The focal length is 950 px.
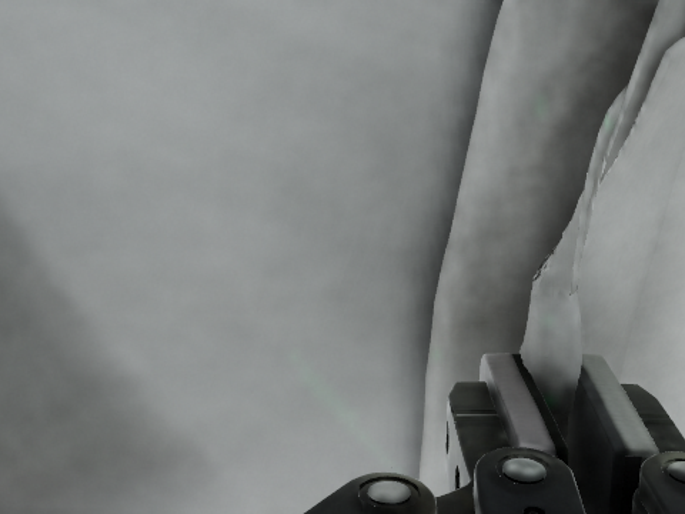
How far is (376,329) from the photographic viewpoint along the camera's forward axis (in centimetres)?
19.3

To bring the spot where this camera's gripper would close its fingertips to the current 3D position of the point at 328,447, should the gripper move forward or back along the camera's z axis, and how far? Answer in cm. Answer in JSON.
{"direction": "forward", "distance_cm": 3.8}

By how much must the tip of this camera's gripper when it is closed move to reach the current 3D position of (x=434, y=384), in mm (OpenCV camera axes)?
(-14, 0, 29)

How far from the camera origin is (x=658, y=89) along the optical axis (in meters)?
0.15

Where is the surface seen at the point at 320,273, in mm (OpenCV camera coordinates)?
(-4, 3, 182)

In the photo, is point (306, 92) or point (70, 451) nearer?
point (306, 92)

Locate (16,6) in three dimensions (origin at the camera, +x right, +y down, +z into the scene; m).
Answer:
(-0.048, -0.037, 0.139)

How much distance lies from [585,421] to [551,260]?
2.6 centimetres

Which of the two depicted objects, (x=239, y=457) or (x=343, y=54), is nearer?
(x=343, y=54)

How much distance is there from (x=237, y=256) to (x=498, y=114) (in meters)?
0.05

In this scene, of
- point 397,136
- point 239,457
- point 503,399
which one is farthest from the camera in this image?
point 239,457

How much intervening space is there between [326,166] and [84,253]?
0.04m

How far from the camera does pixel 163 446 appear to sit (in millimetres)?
191

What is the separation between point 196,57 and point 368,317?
0.216 ft

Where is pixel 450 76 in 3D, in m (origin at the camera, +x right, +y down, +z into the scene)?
(0.019, -0.032, 0.169)

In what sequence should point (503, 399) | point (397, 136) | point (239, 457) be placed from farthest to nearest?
1. point (239, 457)
2. point (397, 136)
3. point (503, 399)

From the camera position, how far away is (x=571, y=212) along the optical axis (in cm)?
18.4

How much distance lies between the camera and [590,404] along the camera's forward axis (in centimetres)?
14.4

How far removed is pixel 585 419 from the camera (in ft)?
0.48

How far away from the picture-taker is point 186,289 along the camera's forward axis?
174 millimetres

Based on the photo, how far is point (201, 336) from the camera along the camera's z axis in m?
0.18

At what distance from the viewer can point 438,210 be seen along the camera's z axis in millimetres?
183

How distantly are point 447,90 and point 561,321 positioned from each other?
4.7 cm

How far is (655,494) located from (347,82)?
83 millimetres

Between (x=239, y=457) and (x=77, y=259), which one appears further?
(x=239, y=457)

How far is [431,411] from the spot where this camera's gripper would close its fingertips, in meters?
0.04

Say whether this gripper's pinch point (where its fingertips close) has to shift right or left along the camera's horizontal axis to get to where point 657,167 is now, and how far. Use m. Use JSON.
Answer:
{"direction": "right", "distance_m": 0.023}
